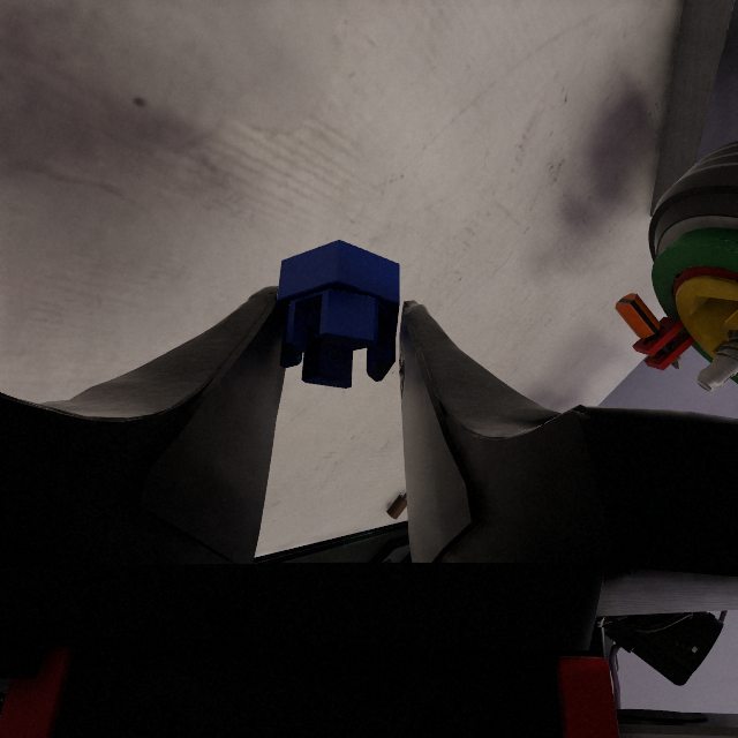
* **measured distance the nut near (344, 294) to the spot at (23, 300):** 11.9 cm
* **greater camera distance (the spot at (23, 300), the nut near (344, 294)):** the spot at (23, 300)
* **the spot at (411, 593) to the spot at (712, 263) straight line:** 28.0 cm
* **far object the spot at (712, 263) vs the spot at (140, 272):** the spot at (712, 263)
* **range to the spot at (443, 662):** 2.9 cm
